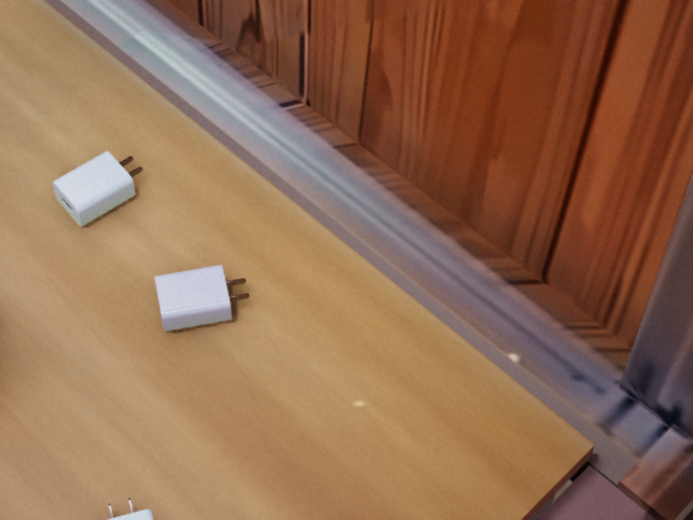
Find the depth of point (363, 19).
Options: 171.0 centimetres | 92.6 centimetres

92.6 centimetres

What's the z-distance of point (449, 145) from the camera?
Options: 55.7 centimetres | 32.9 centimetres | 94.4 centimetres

94.4 centimetres

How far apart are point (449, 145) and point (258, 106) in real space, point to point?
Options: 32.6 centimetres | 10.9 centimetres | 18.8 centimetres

18.8 centimetres

